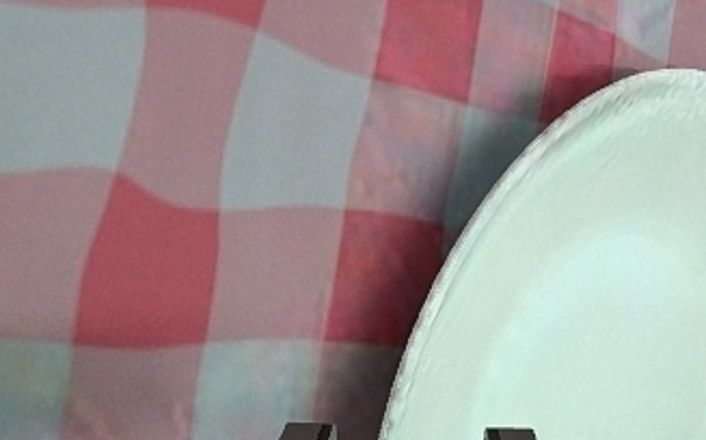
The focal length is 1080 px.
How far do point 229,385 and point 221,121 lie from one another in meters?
0.058

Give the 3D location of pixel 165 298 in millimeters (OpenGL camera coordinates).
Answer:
(-38, -16, -223)

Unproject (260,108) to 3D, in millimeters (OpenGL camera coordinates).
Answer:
(-19, 23, -228)

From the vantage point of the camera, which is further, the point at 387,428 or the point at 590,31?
the point at 590,31

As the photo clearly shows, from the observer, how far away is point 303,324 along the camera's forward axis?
0.247 metres

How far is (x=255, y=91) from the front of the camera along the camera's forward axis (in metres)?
0.227

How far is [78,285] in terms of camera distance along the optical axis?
210mm

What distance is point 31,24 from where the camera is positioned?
0.194 meters

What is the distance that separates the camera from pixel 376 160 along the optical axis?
252 millimetres

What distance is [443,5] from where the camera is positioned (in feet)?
0.839

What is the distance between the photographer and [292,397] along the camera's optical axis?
0.249m

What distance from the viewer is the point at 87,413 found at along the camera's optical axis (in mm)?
217

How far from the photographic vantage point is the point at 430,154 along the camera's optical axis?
262 mm

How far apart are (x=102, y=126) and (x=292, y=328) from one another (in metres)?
0.066

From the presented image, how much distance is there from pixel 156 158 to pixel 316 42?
44 mm

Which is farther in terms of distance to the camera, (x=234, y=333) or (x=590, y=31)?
(x=590, y=31)

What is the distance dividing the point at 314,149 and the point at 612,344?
12.5cm

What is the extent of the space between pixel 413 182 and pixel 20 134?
3.83 inches

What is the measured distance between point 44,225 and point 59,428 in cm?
4.0

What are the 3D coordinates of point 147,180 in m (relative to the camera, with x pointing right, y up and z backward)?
(-0.040, 0.008, -0.215)
